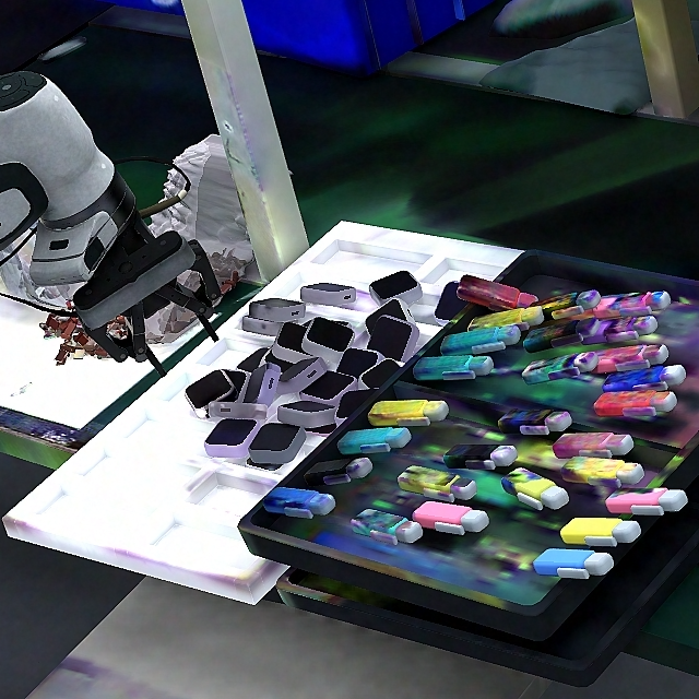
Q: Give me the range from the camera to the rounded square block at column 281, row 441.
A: I'd say 8.8 ft.
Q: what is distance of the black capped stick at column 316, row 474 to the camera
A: Roughly 8.2 ft from the viewpoint.
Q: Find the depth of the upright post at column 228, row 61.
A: Somewhere near 9.5 ft.
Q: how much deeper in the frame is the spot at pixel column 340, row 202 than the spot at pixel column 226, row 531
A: It's 1.8 ft farther away.
